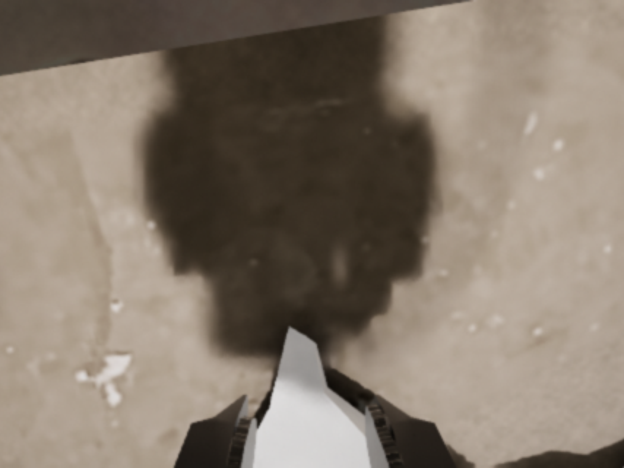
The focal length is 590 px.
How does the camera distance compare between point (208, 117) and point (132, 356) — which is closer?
point (208, 117)

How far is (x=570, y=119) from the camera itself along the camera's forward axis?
0.641 ft

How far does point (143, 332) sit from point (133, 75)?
9.0cm

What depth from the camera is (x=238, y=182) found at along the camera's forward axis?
20.0 cm

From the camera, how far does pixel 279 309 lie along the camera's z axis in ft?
0.69

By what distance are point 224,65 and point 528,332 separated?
0.14 meters

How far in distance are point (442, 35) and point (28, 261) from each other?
6.27 inches

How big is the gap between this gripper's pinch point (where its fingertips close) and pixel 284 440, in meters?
0.04

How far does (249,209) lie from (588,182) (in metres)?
0.12

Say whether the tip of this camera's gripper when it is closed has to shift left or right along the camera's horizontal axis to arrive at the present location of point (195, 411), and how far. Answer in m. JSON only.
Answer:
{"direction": "left", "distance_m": 0.044}

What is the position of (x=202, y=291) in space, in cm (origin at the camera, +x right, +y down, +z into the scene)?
(-3.9, 2.1, 21.0)

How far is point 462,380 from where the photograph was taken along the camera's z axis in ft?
0.72

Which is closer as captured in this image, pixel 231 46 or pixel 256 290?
pixel 231 46

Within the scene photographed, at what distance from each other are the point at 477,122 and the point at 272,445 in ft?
0.43

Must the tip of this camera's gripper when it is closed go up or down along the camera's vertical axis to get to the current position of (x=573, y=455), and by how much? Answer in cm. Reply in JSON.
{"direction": "down", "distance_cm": 3.2}

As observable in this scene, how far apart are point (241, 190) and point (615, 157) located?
0.12m

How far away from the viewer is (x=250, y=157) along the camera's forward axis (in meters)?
0.20

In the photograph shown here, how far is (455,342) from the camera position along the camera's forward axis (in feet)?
0.71

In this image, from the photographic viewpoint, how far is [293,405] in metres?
0.21

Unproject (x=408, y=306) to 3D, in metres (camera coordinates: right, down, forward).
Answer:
(0.034, 0.026, 0.212)

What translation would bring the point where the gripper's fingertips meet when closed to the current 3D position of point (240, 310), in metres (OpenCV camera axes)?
(-0.025, -0.025, 0.029)

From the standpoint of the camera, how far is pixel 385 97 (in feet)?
0.63

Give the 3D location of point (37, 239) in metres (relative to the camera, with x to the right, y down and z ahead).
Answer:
(-0.096, 0.002, 0.205)

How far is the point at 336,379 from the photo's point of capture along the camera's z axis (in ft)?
0.72
